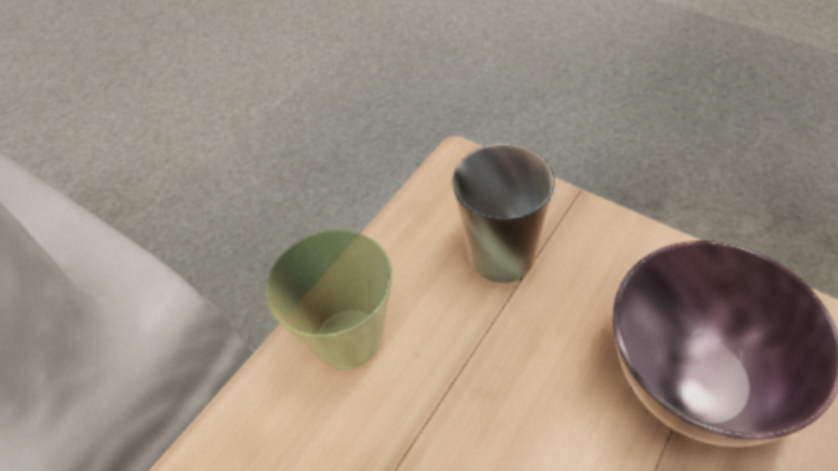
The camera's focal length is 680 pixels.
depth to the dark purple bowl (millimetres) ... 510
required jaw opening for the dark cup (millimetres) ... 69
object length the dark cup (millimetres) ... 111
